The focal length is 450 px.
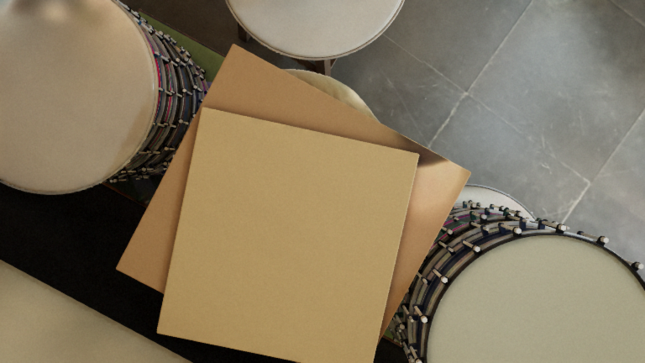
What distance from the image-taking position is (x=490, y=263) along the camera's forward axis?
0.771 m

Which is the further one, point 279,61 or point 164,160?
point 279,61

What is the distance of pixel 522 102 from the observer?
165.4cm

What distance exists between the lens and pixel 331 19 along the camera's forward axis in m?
1.147

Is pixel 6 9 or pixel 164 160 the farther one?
pixel 164 160

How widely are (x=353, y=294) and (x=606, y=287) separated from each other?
1.431ft

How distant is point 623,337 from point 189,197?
0.798m

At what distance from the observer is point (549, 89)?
165.3 cm

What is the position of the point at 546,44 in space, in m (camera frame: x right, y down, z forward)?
(0.817, -0.501, 1.646)

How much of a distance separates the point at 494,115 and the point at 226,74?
45.67 inches

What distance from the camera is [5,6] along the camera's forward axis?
3.354ft

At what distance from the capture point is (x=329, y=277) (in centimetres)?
82.1

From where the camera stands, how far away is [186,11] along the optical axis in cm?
162.3

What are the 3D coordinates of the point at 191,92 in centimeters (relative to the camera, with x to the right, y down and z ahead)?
(-37.9, -25.9, 130.8)

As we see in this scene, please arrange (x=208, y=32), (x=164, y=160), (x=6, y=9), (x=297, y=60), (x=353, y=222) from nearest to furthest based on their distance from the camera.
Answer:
1. (x=353, y=222)
2. (x=6, y=9)
3. (x=164, y=160)
4. (x=297, y=60)
5. (x=208, y=32)

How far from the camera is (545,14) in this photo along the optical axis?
1642 mm

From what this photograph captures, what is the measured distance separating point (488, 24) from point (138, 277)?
1.449 meters

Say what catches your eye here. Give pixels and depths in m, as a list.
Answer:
- striped drum [172,140]: 1.276 m
